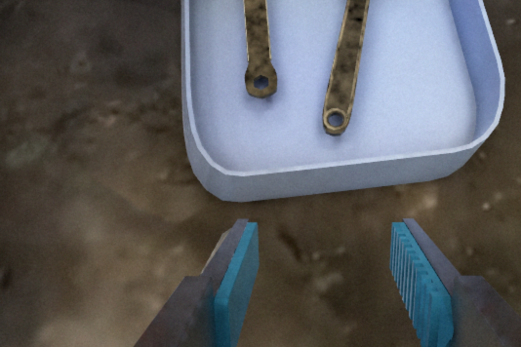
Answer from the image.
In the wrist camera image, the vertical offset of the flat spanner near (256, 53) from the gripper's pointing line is 0.067 m up.
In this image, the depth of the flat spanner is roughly 0.254 m.
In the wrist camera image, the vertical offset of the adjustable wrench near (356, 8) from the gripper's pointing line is 0.095 m up.
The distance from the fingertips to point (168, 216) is 0.144 m.
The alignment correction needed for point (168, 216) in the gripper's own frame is 0.091 m left and 0.029 m down.
